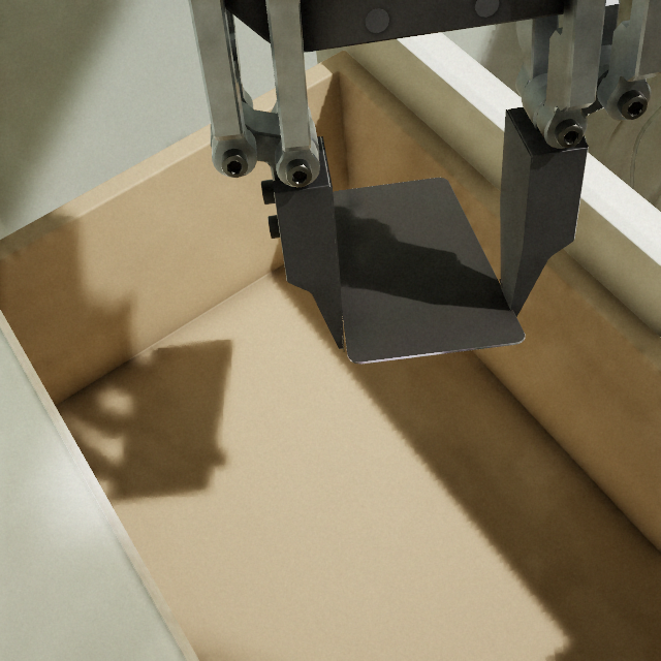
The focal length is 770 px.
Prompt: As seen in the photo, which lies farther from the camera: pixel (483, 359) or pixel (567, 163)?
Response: pixel (483, 359)

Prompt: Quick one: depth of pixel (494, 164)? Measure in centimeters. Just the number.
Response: 29.0

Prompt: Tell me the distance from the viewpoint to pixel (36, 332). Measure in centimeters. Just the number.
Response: 33.8

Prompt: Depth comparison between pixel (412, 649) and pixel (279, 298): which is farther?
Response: pixel (279, 298)

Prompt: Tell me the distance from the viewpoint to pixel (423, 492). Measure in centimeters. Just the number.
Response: 35.0

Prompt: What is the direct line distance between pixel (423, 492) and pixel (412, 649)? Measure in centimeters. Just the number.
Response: 6.7

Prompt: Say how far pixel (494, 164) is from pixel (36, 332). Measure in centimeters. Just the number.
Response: 20.6

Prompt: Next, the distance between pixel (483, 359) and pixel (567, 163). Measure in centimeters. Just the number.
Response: 21.6

